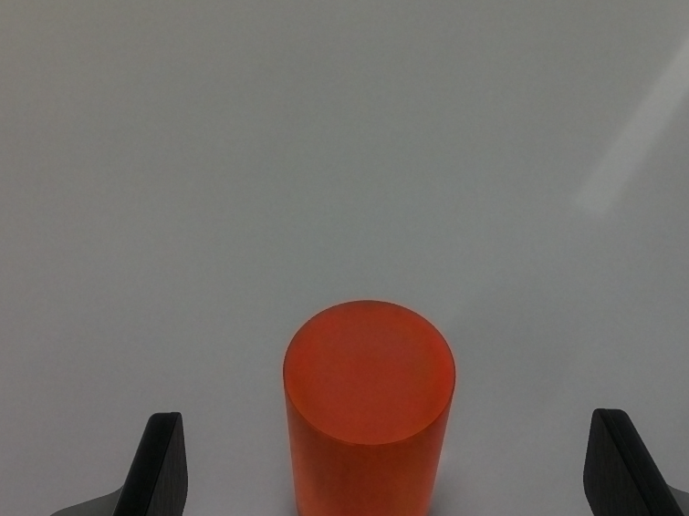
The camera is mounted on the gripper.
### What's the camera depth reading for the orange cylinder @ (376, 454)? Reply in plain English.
Estimated at 200 mm.

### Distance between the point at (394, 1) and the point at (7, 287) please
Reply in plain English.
It's about 267 mm.

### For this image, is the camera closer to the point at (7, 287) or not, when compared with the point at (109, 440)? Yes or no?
No

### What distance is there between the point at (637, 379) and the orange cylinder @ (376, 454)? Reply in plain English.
Around 145 mm, point to point.

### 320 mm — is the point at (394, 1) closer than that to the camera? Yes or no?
No

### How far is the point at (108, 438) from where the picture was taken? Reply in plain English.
Roughly 286 mm.

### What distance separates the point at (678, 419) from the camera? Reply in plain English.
I'd say 292 mm.

